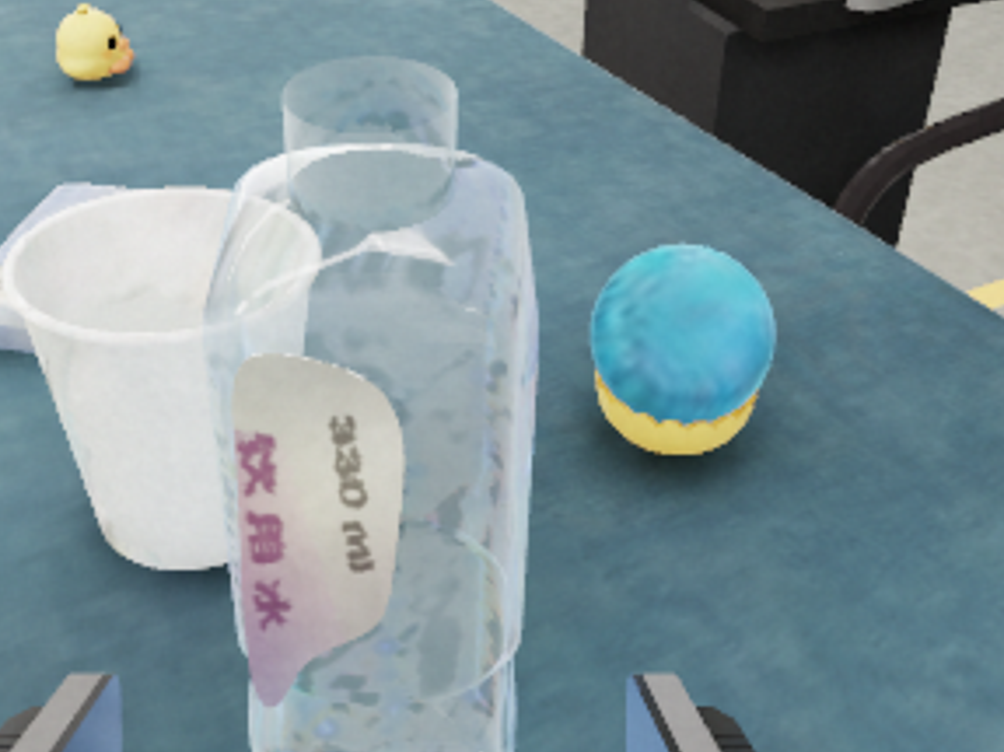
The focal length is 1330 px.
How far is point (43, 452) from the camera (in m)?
0.387
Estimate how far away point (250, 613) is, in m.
0.207
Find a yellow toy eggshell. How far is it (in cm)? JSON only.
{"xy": [631, 424], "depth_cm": 37.3}
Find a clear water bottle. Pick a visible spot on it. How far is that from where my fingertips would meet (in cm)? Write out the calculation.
Where the fingertips would meet: pixel (373, 730), depth ≈ 20.2 cm
Clear water bottle: pixel (348, 634), depth ≈ 20.9 cm
Forward = object depth − fingertip depth = 20.9 − 20.2 = 0.7 cm
Right of the fingertips ≈ -0.4 cm
Down from the fingertips ≈ -1.3 cm
Distance = √(forward² + right² + down²) = √(0.7² + (-0.4)² + (-1.3)²) = 1.5 cm
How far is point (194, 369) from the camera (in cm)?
30.2
